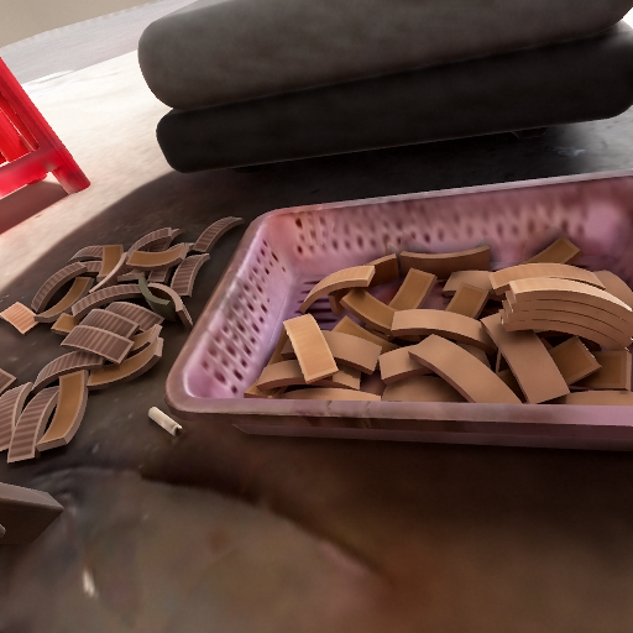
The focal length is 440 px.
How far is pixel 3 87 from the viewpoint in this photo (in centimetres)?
60.5

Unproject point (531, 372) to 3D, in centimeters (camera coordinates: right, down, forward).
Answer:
(11.9, 3.1, 24.2)

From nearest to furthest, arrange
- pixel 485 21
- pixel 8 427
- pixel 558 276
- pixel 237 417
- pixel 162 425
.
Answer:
pixel 237 417 < pixel 558 276 < pixel 162 425 < pixel 8 427 < pixel 485 21

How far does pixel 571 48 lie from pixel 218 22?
0.315m

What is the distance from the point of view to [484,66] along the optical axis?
15.20 inches

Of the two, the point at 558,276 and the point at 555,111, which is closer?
the point at 558,276

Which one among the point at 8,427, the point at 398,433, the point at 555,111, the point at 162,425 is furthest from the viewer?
the point at 555,111

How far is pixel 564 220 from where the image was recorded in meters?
0.317

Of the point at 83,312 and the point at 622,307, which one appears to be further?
the point at 83,312

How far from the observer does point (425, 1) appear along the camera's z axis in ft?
1.186

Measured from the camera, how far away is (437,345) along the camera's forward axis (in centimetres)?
26.5

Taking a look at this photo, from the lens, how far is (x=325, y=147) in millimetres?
461

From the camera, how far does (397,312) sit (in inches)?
11.89

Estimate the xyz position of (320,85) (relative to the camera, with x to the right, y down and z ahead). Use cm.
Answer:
(0.4, -23.2, 44.1)

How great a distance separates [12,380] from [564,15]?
1.789 ft

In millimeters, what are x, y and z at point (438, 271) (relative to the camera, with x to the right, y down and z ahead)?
(95, -35, 341)

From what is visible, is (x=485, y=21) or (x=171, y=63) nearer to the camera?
(x=485, y=21)

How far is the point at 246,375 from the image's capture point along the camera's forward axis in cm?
30.1

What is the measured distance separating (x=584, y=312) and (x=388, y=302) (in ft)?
0.449

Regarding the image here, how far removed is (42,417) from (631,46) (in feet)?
1.772

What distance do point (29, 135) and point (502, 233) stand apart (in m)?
0.678

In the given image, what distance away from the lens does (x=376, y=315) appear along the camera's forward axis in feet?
1.020

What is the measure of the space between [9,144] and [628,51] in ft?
2.868
